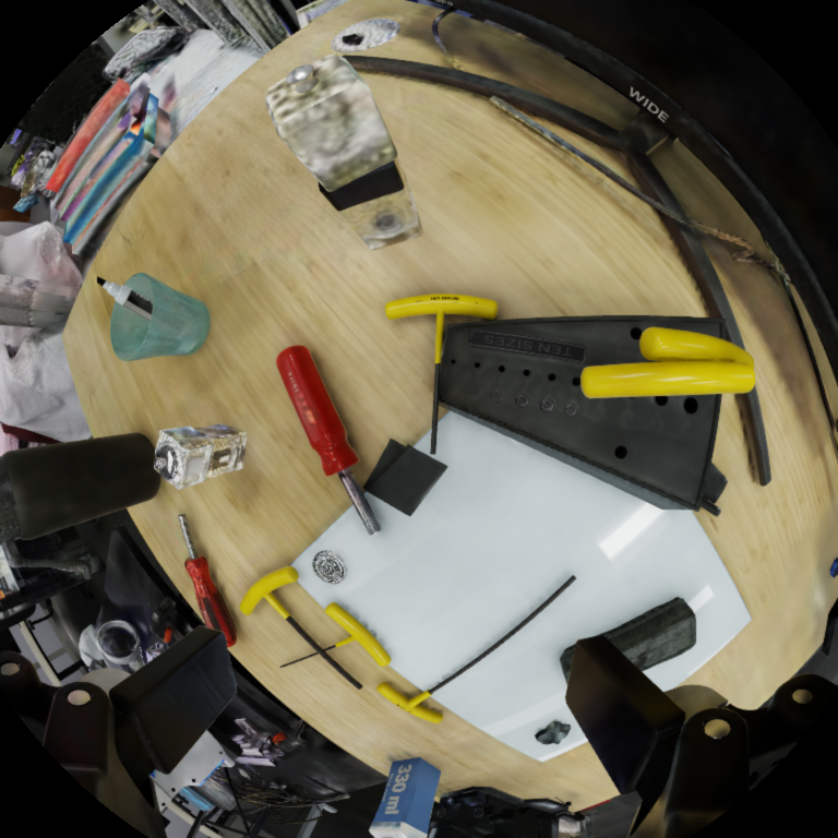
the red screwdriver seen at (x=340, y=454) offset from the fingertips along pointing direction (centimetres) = 15.6
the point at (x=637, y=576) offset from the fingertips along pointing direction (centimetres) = 15.4
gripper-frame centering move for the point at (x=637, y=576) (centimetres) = 18.7 to the right, then 5.0 down
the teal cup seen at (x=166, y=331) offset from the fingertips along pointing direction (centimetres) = 13.0
